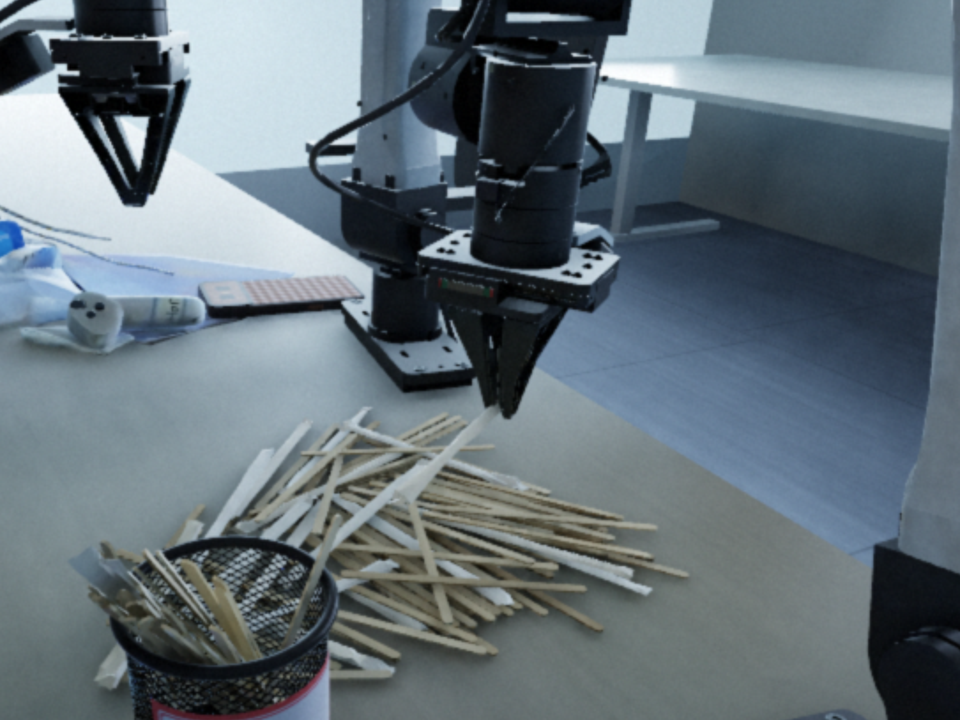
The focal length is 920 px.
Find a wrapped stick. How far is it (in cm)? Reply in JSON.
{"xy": [432, 467], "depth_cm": 49.6}
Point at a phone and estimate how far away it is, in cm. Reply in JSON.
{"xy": [274, 301], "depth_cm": 94.9}
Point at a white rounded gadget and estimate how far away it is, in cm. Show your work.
Location: (98, 317)
Endpoints: (65, 319), (197, 325)
Size in the image = sqrt((197 - 65)**2 + (325 - 319)**2) = 132 px
Real size ~ 12.2 cm
Distance = focal length * real size / size in the image = 920 * 12.2 / 132 = 85.0 cm
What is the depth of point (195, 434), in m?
0.710
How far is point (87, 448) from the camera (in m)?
0.687
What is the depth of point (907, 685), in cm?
28.8
